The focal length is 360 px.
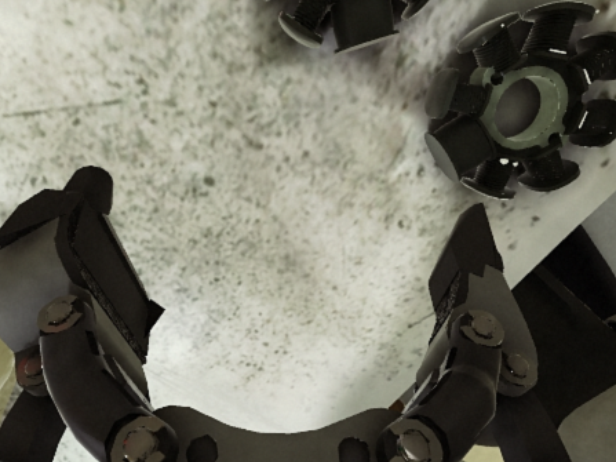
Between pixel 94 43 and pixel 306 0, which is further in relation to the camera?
pixel 94 43

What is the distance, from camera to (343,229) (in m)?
0.221

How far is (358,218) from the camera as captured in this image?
0.219 metres

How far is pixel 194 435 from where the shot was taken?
6.1cm

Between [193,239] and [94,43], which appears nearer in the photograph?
[94,43]

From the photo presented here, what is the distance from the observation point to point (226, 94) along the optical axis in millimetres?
192

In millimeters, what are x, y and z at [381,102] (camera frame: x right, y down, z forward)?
(38, -67, 197)

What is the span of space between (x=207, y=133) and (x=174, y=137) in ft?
0.061

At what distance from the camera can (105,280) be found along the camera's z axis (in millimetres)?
92

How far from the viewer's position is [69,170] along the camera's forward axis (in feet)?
0.662

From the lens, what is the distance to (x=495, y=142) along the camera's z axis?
0.614ft

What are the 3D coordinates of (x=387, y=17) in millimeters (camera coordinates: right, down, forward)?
(33, -91, 162)

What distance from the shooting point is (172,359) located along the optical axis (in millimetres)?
251

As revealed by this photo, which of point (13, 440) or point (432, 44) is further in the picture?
point (432, 44)

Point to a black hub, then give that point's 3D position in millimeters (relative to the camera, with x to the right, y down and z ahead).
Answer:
[564,106], at (119, -57, 182)

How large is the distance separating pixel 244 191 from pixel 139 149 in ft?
0.205

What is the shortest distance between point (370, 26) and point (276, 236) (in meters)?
0.118

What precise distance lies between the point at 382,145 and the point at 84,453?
0.333 metres
